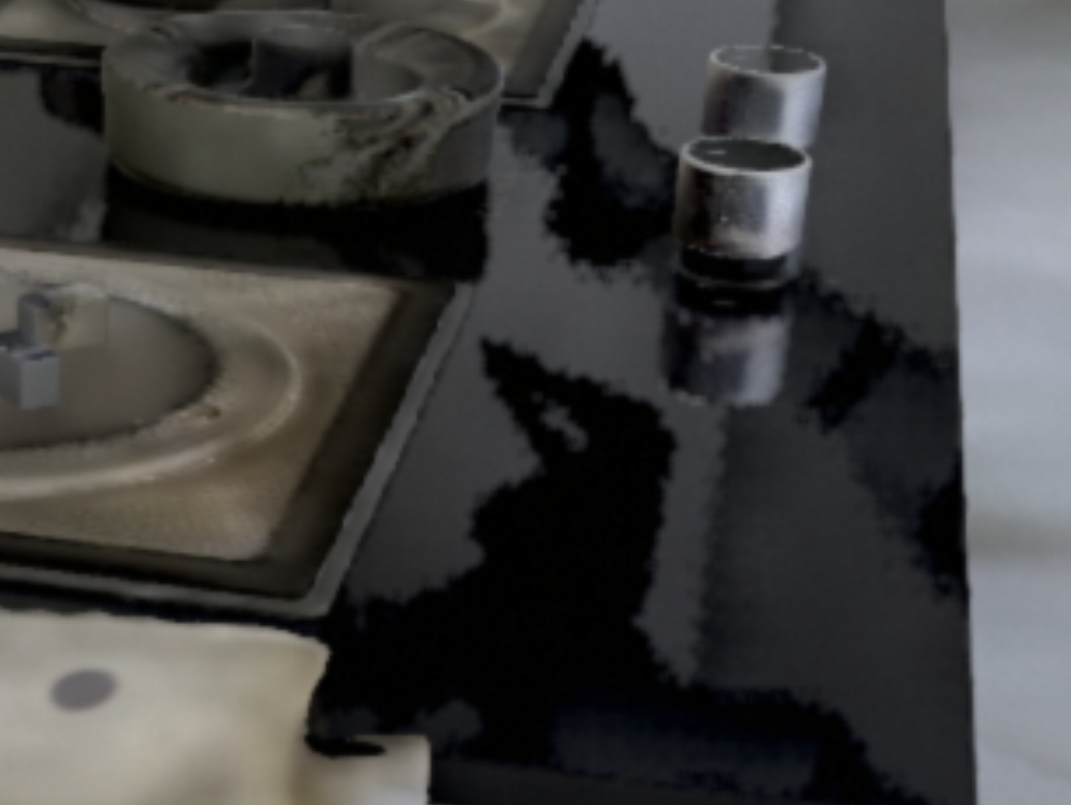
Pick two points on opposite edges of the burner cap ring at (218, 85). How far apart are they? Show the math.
Real size ≈ 12.0 cm
Opposite edges: (105, 112), (496, 112)
Apparent size = 496 - 105 = 391 px
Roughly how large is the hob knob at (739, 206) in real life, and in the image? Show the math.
Real size ≈ 4.4 cm
Opposite edges: (732, 279), (747, 136)
Apparent size = √((747 - 732)² + (279 - 136)²) = 144 px
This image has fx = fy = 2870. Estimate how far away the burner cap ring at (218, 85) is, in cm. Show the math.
Depth = focal length · real size / apparent size = 2870 · 12.0 / 391 = 88.1 cm
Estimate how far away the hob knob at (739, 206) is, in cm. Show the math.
Depth = focal length · real size / apparent size = 2870 · 4.4 / 144 = 87.7 cm
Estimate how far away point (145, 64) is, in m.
0.889
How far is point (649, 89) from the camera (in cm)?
100.9
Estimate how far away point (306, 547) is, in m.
0.637
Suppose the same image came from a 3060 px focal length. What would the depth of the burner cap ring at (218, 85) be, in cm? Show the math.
Depth = focal length · real size / apparent size = 3060 · 12.0 / 391 = 93.9 cm
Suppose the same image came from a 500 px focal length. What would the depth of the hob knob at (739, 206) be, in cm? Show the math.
Depth = focal length · real size / apparent size = 500 · 4.4 / 144 = 15.3 cm
